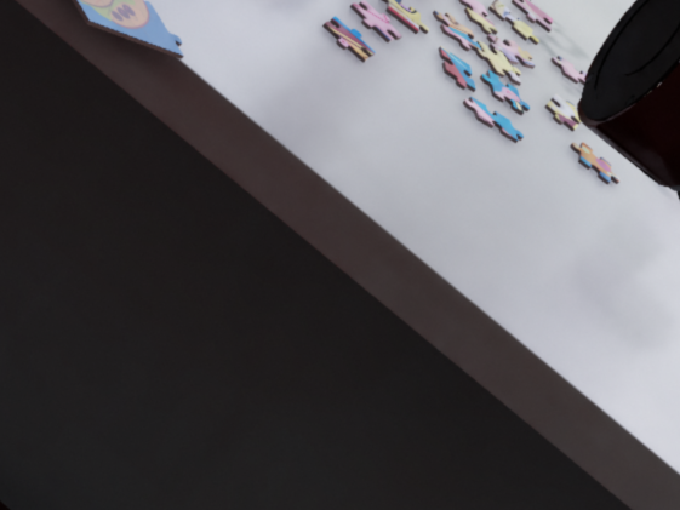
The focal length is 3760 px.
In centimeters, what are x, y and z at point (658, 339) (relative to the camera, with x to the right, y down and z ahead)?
(11.6, 3.1, 136.3)

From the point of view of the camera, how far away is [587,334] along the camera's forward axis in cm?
131.7

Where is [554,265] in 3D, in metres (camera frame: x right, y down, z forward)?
(0.077, 0.004, 1.349)

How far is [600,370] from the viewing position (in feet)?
4.263

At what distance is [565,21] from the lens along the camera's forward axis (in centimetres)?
159.1

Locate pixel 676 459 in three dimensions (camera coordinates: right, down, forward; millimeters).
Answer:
(115, 70, 1282)

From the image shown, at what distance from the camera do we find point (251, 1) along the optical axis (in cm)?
134.8

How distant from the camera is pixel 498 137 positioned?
1.416 meters

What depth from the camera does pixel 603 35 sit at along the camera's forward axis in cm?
161.2

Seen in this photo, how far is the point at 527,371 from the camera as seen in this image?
127.2 cm

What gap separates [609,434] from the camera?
1274 millimetres

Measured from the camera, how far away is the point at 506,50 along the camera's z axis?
1.497 metres
